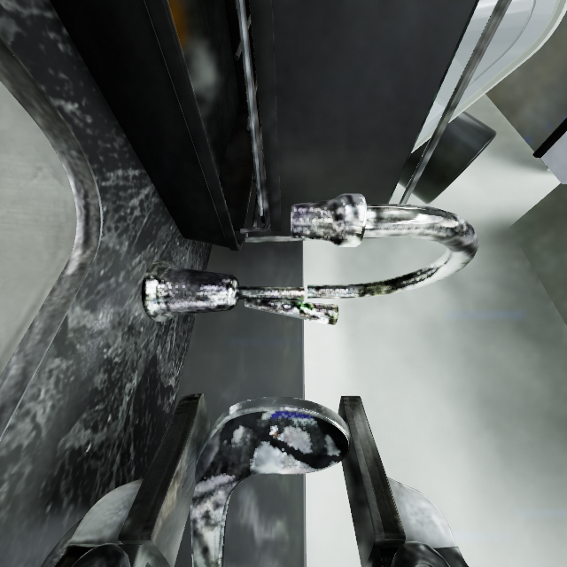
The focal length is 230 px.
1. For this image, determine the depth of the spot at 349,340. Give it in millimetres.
roughly 223 millimetres
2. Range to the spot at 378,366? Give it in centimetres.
roughly 21.1 centimetres
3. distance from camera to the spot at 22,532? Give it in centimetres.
roughly 8.1 centimetres
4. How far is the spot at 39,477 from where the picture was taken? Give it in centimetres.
roughly 8.6 centimetres
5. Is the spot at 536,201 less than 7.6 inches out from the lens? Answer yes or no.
no
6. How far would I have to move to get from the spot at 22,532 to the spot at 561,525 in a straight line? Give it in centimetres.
roughly 29.7 centimetres
